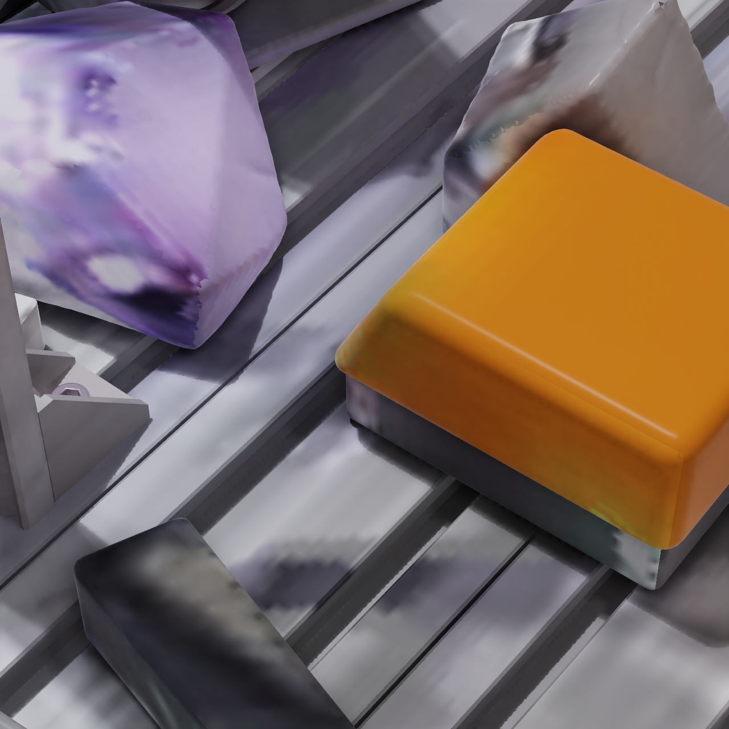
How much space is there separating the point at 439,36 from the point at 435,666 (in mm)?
219

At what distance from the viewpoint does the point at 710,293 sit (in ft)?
1.65

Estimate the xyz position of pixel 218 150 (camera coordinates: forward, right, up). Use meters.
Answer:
(0.571, -0.037, 0.055)

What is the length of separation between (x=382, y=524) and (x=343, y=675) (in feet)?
0.14

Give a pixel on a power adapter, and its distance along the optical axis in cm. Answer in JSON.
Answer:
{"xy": [151, 635], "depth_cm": 47.9}

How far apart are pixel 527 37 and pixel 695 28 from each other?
0.08 metres

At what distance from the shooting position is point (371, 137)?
2.050 ft

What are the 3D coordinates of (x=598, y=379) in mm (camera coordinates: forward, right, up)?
(486, 51, -3)

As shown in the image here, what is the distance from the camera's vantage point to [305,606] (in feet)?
1.71

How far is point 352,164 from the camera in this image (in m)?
0.62

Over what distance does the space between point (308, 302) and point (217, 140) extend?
49 millimetres

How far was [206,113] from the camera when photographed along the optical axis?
0.57 m

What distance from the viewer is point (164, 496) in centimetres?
54.2

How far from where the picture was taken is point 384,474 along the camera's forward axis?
21.49 inches

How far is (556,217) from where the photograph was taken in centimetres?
51.8

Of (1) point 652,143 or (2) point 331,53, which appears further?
(2) point 331,53

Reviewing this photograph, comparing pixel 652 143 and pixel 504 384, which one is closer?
pixel 504 384

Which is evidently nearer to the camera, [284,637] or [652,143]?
[284,637]
